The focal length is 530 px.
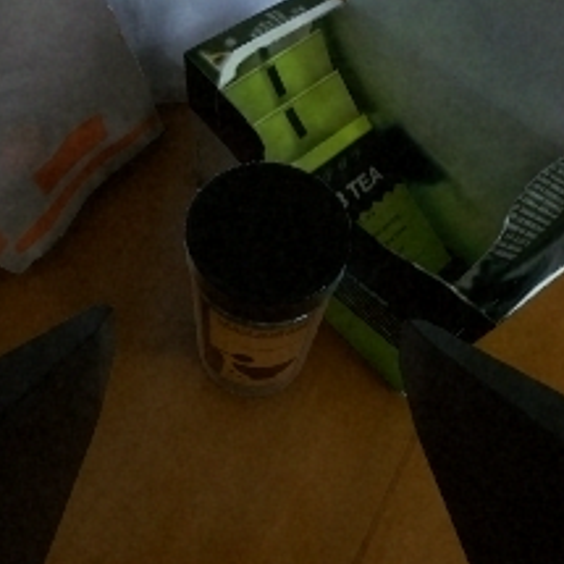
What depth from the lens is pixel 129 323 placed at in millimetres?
218

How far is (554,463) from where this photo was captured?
0.070 meters

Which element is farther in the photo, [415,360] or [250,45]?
[250,45]

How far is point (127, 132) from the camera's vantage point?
9.02 inches

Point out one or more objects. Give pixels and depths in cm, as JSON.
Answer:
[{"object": "spice jar", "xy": [250, 371], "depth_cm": 18.1}, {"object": "tea packaging", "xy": [310, 56], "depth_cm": 21.6}]

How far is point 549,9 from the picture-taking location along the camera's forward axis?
0.471 ft

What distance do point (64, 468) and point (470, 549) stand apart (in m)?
0.063

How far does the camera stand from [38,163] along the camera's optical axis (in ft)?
0.631

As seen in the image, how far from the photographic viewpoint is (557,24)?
145 millimetres

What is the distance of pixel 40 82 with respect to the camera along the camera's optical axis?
178mm

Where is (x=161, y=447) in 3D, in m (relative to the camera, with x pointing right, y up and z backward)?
(-0.045, -0.056, -0.201)

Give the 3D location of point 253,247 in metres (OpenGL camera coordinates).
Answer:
(-0.008, 0.011, -0.137)

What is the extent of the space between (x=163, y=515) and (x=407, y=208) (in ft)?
0.502

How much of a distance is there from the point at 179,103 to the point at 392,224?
13.3cm

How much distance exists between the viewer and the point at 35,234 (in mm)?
215
